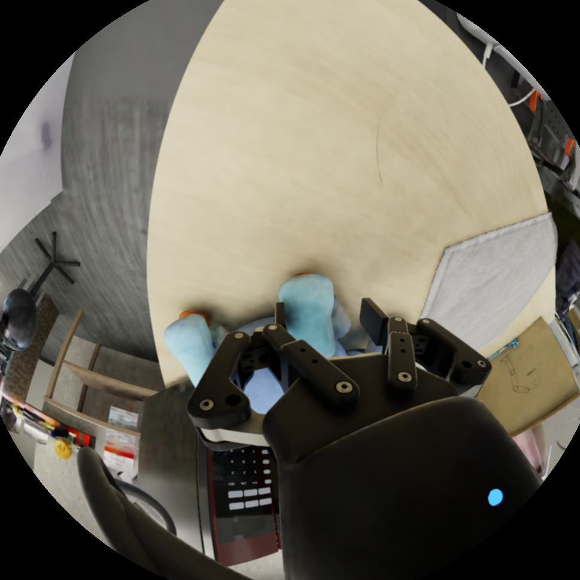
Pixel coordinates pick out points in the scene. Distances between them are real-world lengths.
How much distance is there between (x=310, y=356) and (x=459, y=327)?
35.7 cm

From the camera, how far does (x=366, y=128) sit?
10.0cm

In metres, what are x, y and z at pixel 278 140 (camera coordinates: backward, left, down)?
(-0.105, 0.007, -0.085)

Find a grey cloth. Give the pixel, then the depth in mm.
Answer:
[472, 298], 238 mm

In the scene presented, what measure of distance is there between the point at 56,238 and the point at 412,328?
203.9 cm

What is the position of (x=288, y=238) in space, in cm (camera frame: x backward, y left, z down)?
(-15.7, 0.1, -3.7)

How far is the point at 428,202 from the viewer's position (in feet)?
0.451

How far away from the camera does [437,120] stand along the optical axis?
0.293 feet

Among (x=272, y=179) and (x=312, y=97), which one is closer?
(x=312, y=97)

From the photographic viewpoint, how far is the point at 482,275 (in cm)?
20.2

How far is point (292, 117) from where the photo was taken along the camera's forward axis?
0.312ft

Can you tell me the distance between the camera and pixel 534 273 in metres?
0.216

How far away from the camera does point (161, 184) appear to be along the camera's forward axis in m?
0.114

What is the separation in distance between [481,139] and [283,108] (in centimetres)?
15.0

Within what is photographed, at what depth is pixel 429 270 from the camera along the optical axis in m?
0.193

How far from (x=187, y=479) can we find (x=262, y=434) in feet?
0.862

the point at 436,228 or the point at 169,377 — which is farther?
the point at 169,377

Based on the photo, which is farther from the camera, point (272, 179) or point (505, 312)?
point (505, 312)
